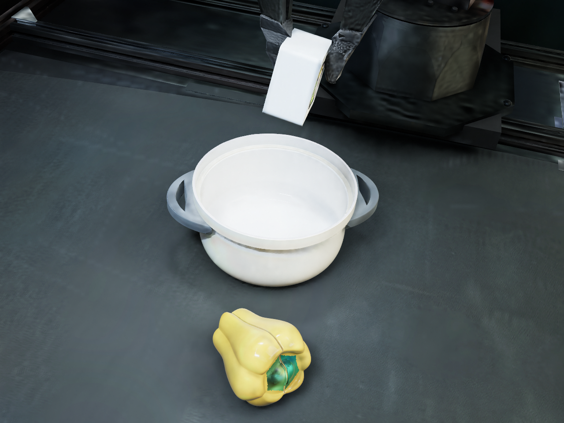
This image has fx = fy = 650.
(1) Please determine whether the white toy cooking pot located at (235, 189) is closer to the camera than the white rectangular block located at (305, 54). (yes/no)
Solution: no
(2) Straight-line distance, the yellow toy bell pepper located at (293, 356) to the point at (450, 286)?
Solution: ~15.5 cm
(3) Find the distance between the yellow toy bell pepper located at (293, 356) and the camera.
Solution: ~38.0 cm
